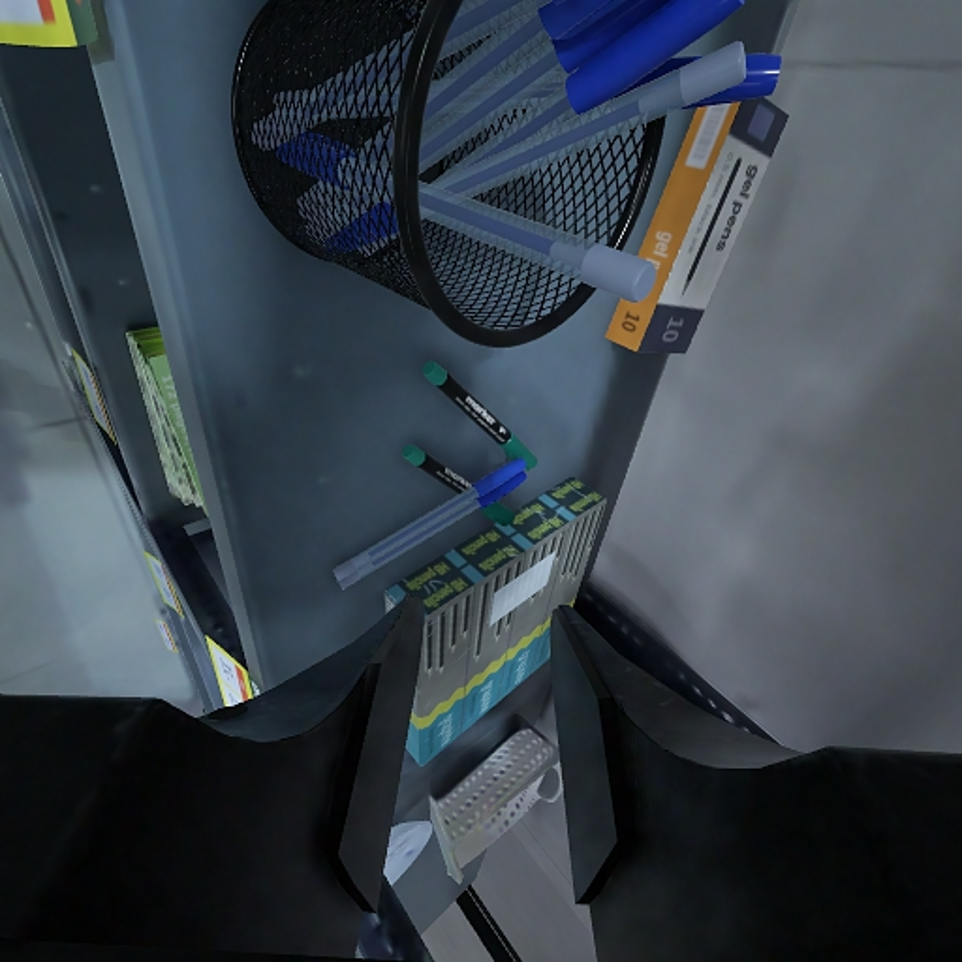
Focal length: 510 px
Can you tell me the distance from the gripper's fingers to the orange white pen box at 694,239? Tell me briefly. I'd put it at 299 millimetres.
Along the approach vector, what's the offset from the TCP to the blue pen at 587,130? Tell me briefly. Looks like 71 millimetres.
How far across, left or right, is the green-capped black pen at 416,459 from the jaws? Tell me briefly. That's 42 millimetres to the left.
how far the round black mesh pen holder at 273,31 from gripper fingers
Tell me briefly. That's about 162 millimetres.
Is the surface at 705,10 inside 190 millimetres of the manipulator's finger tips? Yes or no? Yes.
